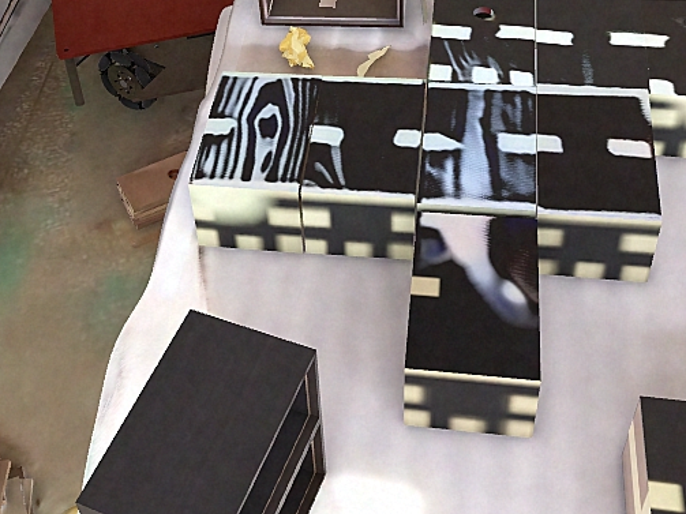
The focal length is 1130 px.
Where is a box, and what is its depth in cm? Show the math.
Pixel: (585, 141)
Endpoints: (597, 278), (599, 87)
Size in the image = √((599 − 597)² + (278 − 87)²) = 191 px
True size ≈ 24.2 cm
Distance = focal length × true size ÷ size in the image = 1130 × 24.2 ÷ 191 = 143.2 cm
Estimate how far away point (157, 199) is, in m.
2.065
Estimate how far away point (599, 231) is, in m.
1.267
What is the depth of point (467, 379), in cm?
113.0
